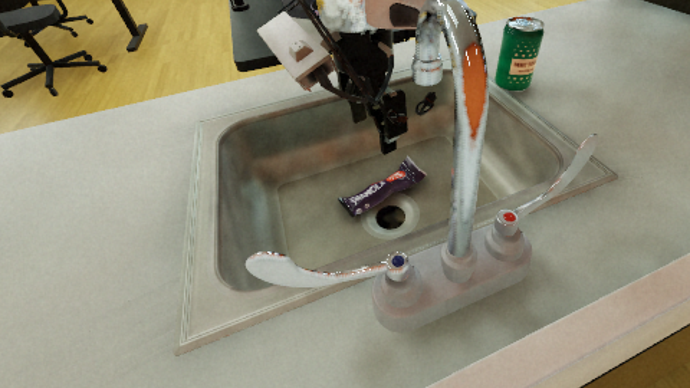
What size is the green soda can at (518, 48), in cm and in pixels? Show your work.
Physical size ~ 11.1 cm
Edges: (508, 91), (527, 17)
Size in the image = sqrt((527 - 508)**2 + (91 - 17)**2) = 76 px
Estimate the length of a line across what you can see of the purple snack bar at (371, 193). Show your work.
Physical size ~ 13.3 cm
Edges: (346, 210), (416, 166)
Size in the image = sqrt((416 - 346)**2 + (210 - 166)**2) = 83 px
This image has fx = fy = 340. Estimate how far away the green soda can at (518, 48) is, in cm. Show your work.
Depth = focal length * physical size / size in the image = 340 * 11.1 / 76 = 49.7 cm
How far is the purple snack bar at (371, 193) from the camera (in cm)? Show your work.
Depth = focal length * physical size / size in the image = 340 * 13.3 / 83 = 54.5 cm
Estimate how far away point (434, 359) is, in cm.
26.6
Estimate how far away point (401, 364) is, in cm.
26.6
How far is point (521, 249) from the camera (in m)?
0.295
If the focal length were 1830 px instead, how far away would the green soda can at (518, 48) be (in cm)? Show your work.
Depth = focal length * physical size / size in the image = 1830 * 11.1 / 76 = 267.3 cm
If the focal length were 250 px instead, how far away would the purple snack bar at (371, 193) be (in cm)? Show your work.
Depth = focal length * physical size / size in the image = 250 * 13.3 / 83 = 40.1 cm
